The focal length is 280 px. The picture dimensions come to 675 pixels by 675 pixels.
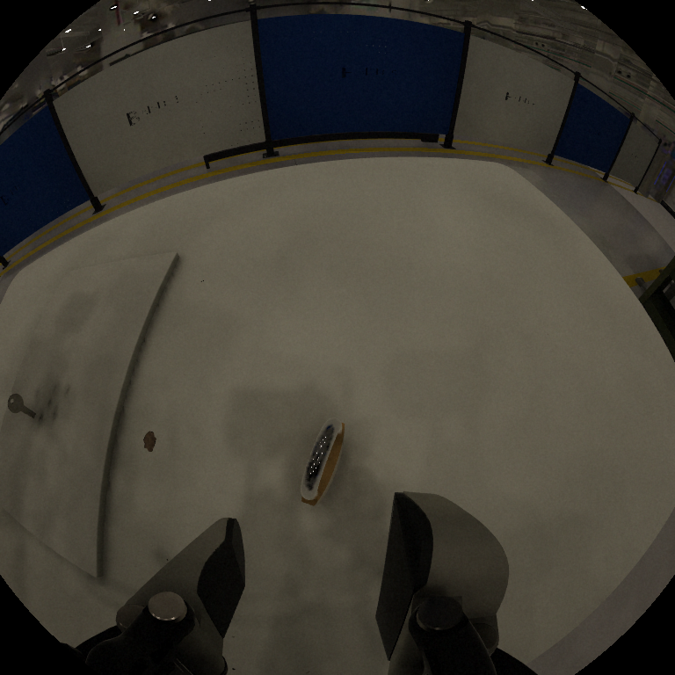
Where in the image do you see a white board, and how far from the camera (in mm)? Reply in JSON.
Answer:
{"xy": [78, 362], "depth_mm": 182}

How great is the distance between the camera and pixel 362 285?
9.08 inches

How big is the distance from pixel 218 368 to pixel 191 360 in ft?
0.083

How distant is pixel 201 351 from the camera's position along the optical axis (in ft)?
0.651

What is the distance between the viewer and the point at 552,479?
0.463 feet

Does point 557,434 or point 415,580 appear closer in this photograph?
point 415,580

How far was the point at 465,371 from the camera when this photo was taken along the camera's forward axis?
0.188 meters

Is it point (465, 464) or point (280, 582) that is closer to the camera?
point (280, 582)

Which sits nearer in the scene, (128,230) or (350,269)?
(350,269)

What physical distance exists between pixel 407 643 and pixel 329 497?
124 mm

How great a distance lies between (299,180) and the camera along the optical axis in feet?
1.093

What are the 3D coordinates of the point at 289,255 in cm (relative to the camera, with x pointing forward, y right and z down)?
(25.1, -4.4, -7.6)

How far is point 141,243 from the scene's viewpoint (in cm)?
27.8

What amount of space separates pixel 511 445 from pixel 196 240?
0.344 meters

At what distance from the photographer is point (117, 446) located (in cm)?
15.5

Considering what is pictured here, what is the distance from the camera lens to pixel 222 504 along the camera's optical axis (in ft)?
0.465

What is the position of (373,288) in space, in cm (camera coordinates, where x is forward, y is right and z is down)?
(22.9, 3.0, -4.0)

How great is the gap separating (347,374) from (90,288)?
296mm
